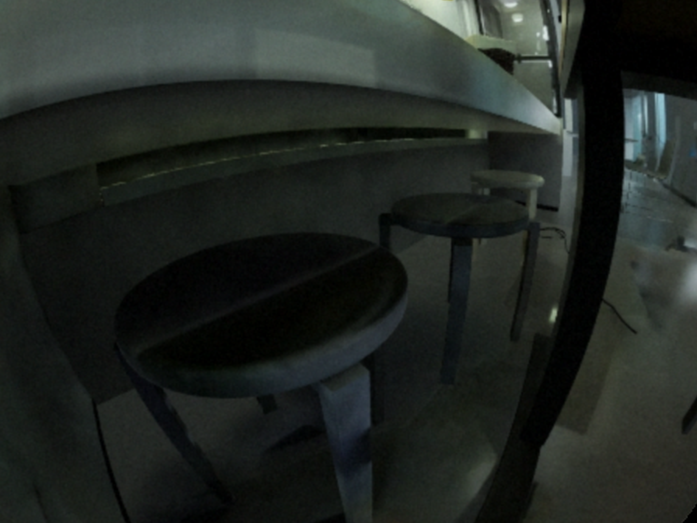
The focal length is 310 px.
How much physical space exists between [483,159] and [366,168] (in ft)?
5.06

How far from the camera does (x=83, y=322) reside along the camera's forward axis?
562 mm

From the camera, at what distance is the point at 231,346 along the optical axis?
0.22 m

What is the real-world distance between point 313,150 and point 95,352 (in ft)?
2.99

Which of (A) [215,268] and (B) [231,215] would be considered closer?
(A) [215,268]

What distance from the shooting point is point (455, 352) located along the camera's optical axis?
665mm

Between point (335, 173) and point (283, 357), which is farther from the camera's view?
point (335, 173)

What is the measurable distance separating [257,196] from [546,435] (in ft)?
3.13

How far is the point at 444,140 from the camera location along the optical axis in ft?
5.29

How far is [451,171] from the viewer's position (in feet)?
6.05

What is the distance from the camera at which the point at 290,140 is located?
1.12m

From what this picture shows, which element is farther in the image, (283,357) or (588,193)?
(588,193)

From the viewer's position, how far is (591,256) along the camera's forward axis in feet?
1.01

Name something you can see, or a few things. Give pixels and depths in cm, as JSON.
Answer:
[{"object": "stool", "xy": [507, 215], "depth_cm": 62.7}]

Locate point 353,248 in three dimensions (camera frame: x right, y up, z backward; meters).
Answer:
(0.008, 0.019, -0.432)

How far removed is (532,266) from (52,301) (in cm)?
124.2

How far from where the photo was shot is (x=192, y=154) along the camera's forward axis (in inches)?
33.50

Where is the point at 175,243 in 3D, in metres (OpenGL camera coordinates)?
(-0.466, 0.044, -0.729)
